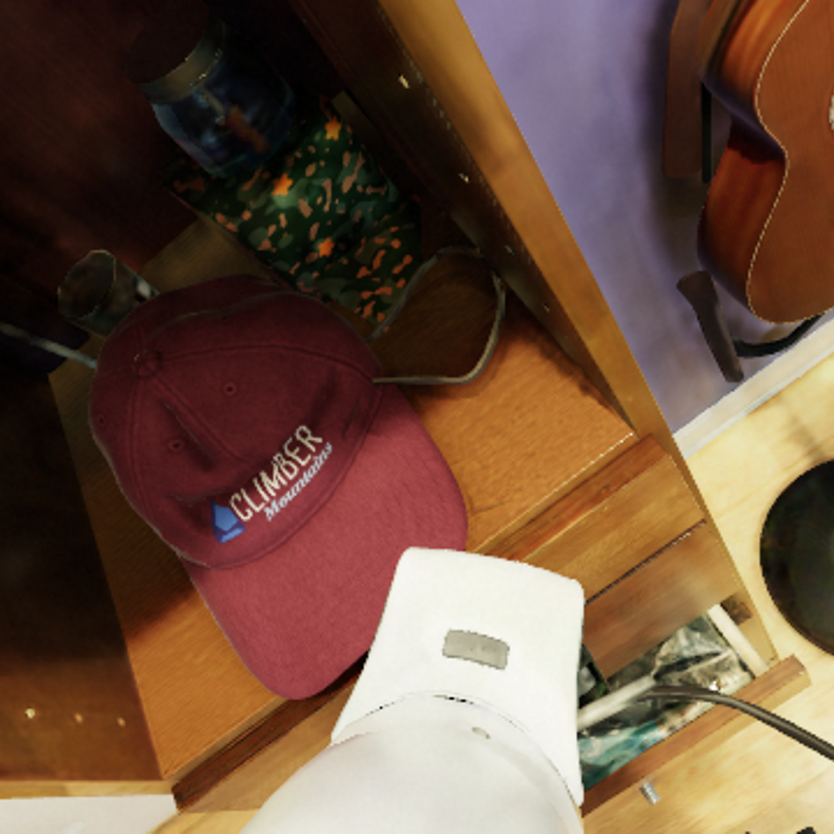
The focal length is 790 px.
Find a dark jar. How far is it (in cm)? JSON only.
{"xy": [235, 82], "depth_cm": 42.9}
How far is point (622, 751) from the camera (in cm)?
71.8
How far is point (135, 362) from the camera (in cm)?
43.6
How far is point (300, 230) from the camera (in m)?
0.49
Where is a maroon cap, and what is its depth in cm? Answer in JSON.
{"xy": [288, 501], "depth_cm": 42.6}
